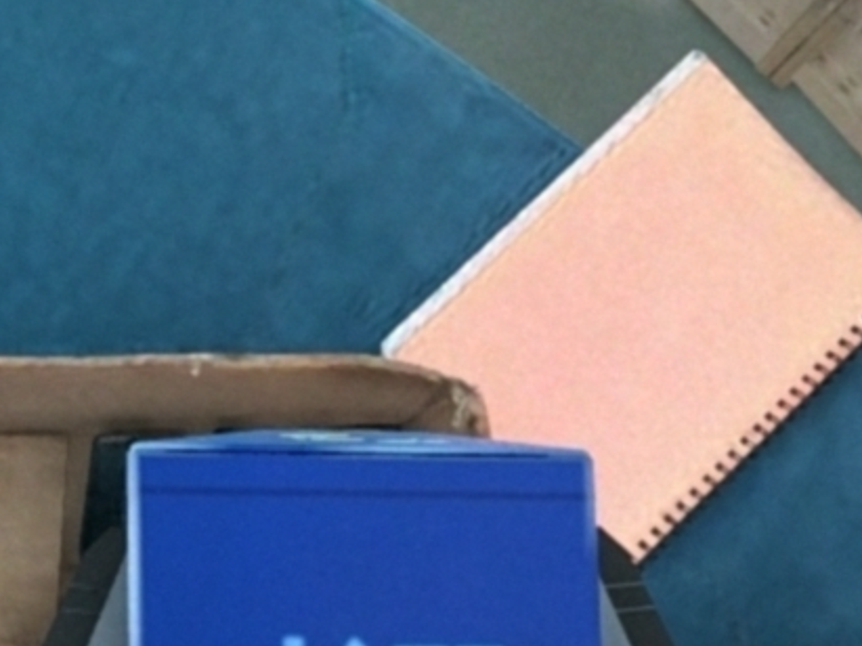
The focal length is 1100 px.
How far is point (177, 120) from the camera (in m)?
0.50
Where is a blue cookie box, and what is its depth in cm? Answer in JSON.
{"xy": [407, 611], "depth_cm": 10.5}
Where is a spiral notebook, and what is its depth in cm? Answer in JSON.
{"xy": [621, 277], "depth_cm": 49.6}
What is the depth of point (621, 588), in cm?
13.6
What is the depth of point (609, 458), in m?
0.49
